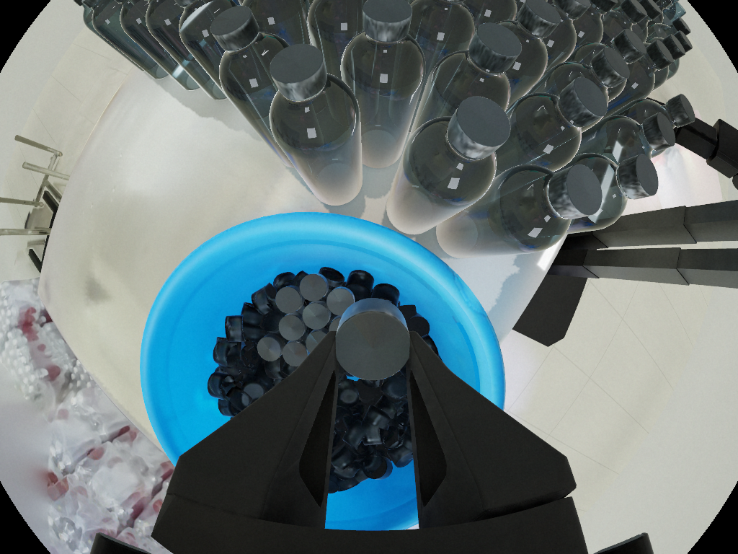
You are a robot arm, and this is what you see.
| nearer to lens (the capped transparent bottle at 315,152 / the dark grey cap at 370,353) | dark grey cap |
| pixel 251,263 or pixel 636,169 farther away | pixel 251,263 |
| more remote of pixel 422,466 and pixel 477,389 | pixel 477,389 |
